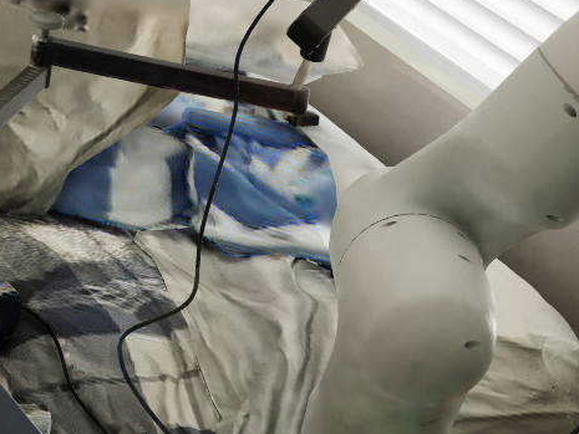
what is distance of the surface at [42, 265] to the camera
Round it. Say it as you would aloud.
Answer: two hundred thirty-one centimetres
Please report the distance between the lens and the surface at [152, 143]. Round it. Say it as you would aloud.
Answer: two hundred fifty-three centimetres
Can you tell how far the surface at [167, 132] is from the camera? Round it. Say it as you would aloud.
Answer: two hundred sixty-three centimetres
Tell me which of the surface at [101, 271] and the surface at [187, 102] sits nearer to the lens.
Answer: the surface at [101, 271]
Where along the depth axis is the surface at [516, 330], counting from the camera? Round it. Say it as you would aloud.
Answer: two hundred forty-eight centimetres
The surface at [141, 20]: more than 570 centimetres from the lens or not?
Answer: nope
